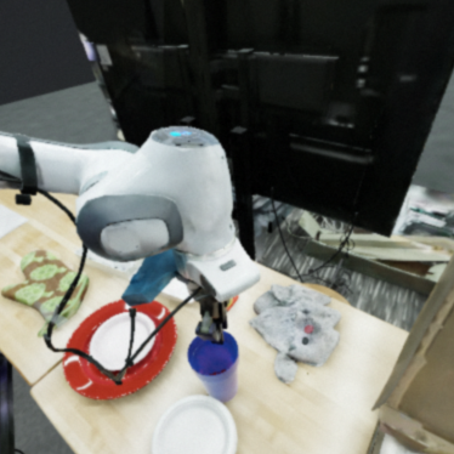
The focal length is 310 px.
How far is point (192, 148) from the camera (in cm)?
29.7
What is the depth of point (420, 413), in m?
0.53
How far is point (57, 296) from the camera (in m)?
0.82
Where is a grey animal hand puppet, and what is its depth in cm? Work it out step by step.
Pixel: (298, 317)
Edges: (275, 284), (320, 366)
Apparent size = sqrt((320 - 275)^2 + (366 - 284)^2) = 94 px
Real size ≈ 21.8 cm
Distance from the camera = focal length * real size / apparent size = 310 * 21.8 / 94 = 71.9 cm
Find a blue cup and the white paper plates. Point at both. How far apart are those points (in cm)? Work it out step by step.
Blue cup: pixel (225, 385), depth ≈ 54.0 cm
White paper plates: pixel (183, 449), depth ≈ 54.9 cm
Gap in the image plane ≈ 14.0 cm
Depth gap = 54.9 - 54.0 = 0.9 cm
Straight-line distance = sqrt(gap in the image plane^2 + depth gap^2) = sqrt(14.0^2 + 0.9^2) = 14.0 cm
